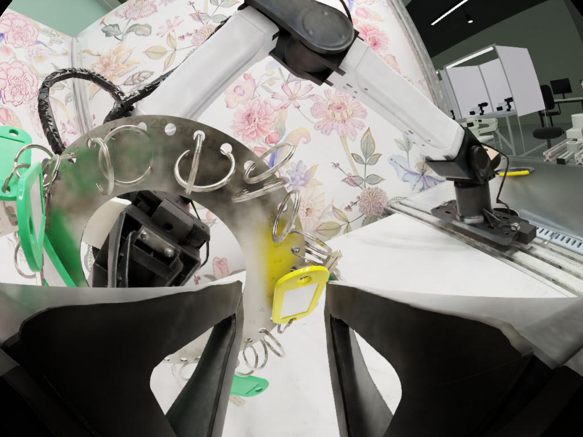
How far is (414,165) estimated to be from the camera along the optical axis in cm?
62.6

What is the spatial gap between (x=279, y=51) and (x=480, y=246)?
41.2 cm

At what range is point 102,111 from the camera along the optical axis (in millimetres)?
521

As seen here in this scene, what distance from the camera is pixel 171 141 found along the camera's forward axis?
7.3 cm

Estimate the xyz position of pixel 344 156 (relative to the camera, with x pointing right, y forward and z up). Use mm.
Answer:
(136, 607, 161)

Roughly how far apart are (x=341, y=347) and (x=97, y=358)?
0.064 metres

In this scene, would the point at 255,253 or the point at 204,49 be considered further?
the point at 204,49

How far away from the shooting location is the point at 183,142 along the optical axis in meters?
0.075

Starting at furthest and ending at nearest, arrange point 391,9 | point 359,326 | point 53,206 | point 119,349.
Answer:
1. point 391,9
2. point 53,206
3. point 359,326
4. point 119,349

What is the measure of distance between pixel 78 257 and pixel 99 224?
92 millimetres

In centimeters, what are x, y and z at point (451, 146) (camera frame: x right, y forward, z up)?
(21.0, 26.4, 9.5)

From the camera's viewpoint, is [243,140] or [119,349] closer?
[119,349]

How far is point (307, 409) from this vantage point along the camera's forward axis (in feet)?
0.575

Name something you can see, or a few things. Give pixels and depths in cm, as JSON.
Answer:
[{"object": "green key tag", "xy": [25, 187], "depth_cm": 2.7}, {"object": "steel keyring hoop", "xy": [86, 182], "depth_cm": 6.8}, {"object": "yellow key tag", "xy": [292, 308], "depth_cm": 10.5}]

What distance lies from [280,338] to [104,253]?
23.4 cm

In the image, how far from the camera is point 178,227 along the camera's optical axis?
0.513ft

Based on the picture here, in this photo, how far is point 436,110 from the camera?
0.259m

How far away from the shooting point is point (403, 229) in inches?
18.16
